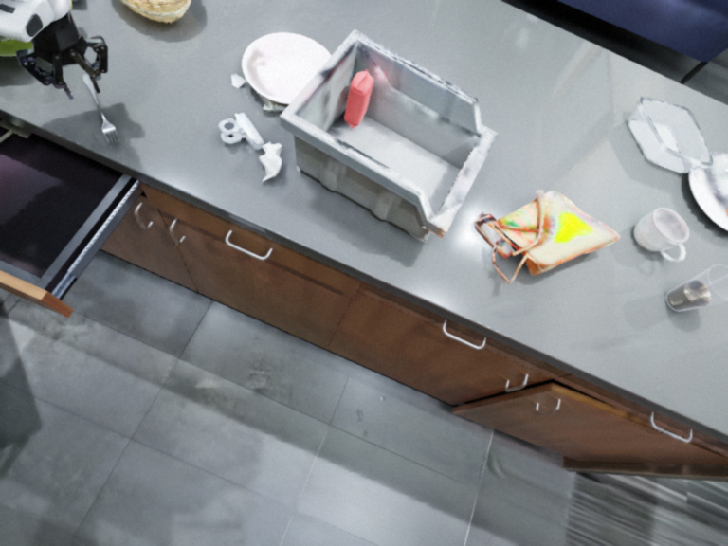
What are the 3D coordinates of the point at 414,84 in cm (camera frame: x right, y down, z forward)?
(10.3, -38.1, 89.6)

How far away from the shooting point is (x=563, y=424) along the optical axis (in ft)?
4.14

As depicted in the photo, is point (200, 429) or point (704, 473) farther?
point (200, 429)

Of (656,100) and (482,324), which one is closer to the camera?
(482,324)

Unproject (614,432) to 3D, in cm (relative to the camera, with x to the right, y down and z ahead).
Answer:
(66.4, 42.3, 117.1)

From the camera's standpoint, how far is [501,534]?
1.60 meters

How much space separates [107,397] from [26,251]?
2.695ft

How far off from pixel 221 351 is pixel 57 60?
1117 millimetres

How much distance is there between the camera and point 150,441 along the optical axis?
1.51 metres

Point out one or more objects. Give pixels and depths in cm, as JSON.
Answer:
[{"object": "multicolored pouch", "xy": [569, 229], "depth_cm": 92.1}, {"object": "gray bin", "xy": [443, 136], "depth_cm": 96.6}, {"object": "white mug", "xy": [656, 235], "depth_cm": 97.8}, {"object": "clear tub", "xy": [677, 132], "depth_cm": 118.8}, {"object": "door", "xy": [557, 427], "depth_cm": 132.0}, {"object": "silver fork", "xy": [108, 128], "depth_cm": 89.3}]

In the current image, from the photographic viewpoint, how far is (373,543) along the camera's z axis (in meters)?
1.51

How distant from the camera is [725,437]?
2.974ft

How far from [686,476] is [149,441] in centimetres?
164.1

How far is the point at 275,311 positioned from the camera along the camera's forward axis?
56.98 inches

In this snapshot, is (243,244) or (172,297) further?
(172,297)

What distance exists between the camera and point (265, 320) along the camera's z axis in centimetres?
160.3

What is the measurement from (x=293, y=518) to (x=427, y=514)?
47.3 centimetres

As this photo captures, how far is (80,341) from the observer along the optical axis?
1.58m
